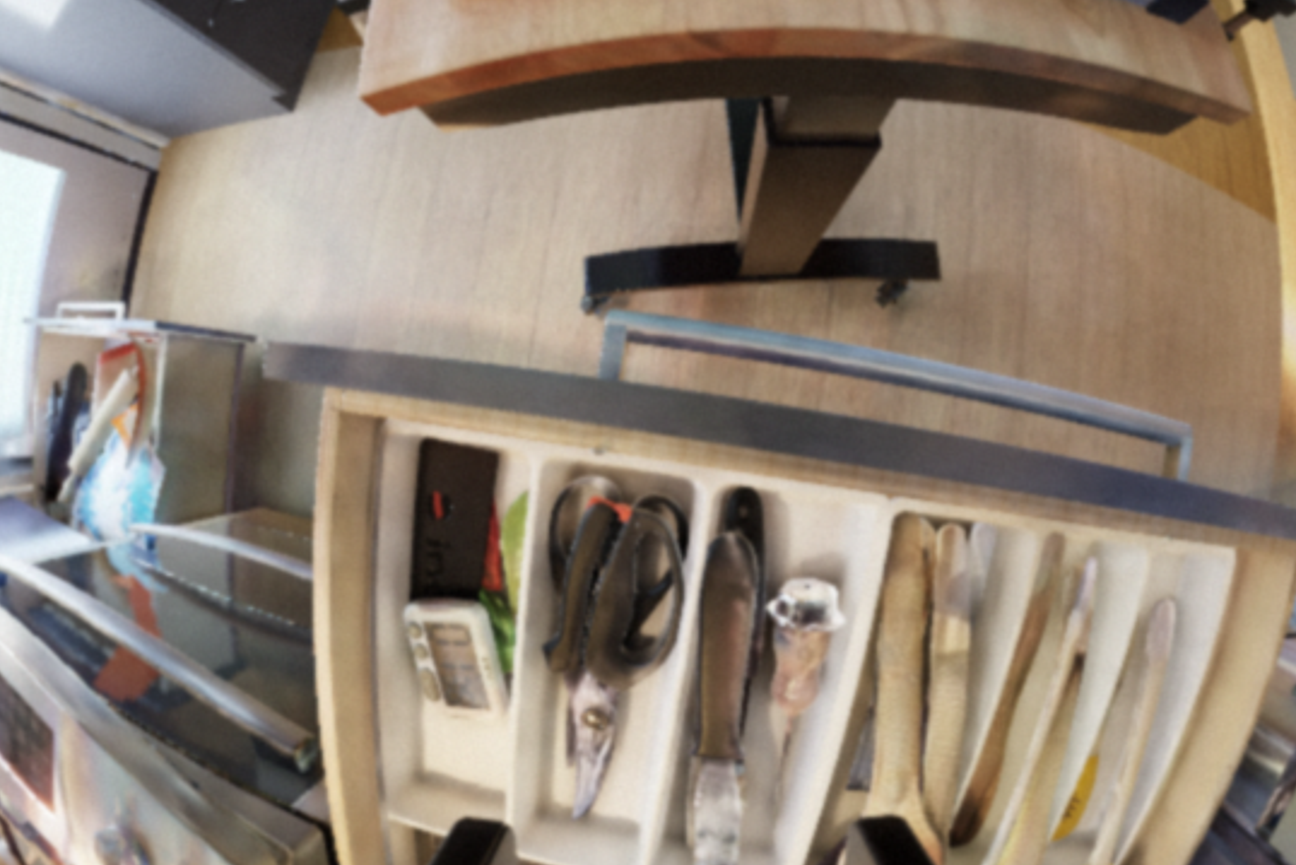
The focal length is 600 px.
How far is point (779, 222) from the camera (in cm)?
65.1
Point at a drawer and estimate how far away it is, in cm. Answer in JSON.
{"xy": [1123, 502], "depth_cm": 22.2}
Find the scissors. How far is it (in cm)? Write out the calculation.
Position in the image: (608, 658)
Opposite edges: (542, 645), (647, 676)
Apparent size = sqrt((647 - 542)^2 + (676 - 645)^2) = 109 px
Actual size: about 6.4 cm
Depth = focal length * actual size / apparent size = 600 * 6.4 / 109 = 35.2 cm
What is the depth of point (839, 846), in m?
0.331
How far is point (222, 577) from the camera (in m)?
0.721
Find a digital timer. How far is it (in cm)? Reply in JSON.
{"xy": [466, 632], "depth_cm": 33.7}
